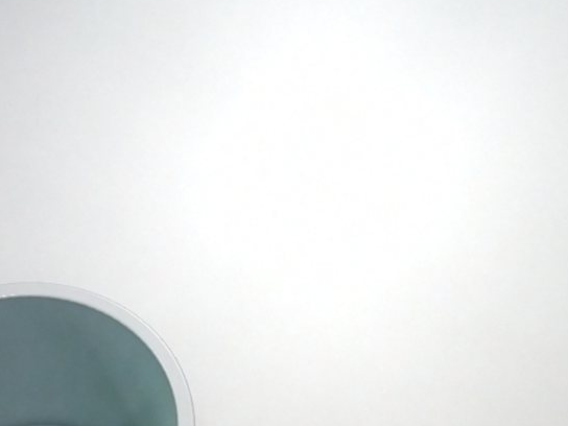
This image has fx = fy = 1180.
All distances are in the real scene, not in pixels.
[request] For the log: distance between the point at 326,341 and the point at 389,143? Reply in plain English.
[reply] The distance is about 10.0 cm.
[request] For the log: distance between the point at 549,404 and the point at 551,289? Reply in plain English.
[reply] The distance is about 5.0 cm.
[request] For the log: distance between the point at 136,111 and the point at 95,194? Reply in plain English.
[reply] The distance is about 4.5 cm.
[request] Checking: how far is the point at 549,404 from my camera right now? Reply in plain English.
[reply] Roughly 41.7 cm.
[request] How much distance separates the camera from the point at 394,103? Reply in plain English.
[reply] About 49.5 cm from the camera.
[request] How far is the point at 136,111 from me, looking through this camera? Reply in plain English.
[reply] Its depth is about 47.6 cm.
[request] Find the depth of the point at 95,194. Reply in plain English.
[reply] Looks like 44.8 cm.
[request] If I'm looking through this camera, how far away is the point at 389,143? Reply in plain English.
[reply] That's 48.2 cm.
